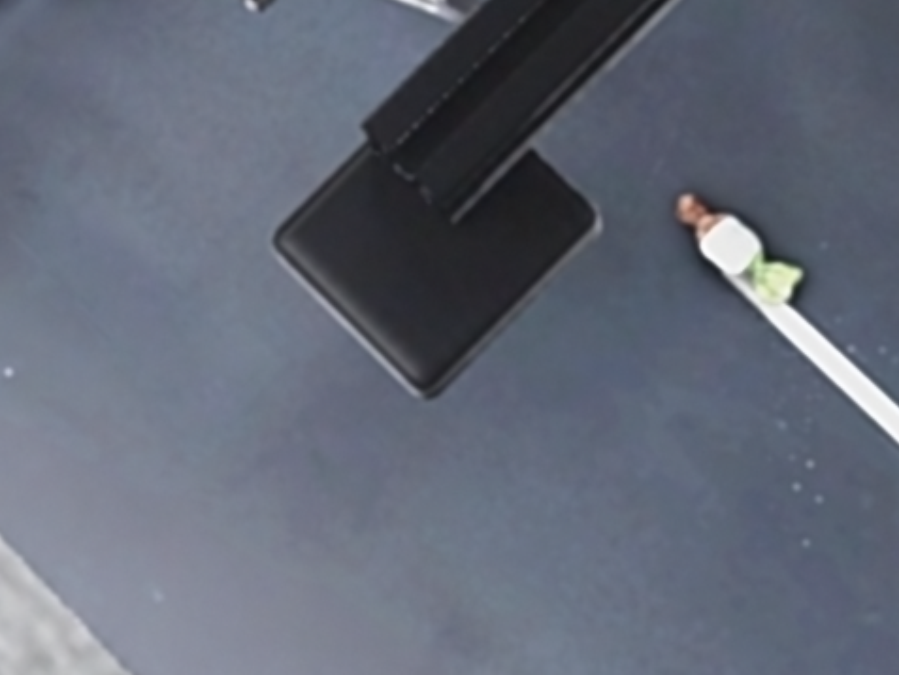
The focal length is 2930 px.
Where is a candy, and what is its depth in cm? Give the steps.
Pixel: (722, 249)
Edge pixels: (678, 207), (789, 293)
Apparent size = sqrt((789 - 678)^2 + (293 - 207)^2) = 140 px
Physical size ≈ 6.4 cm
Distance from the camera = focal length * physical size / apparent size = 2930 * 6.4 / 140 = 133.9 cm
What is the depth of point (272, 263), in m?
1.369
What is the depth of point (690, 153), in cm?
134.2
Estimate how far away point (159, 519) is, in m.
1.352
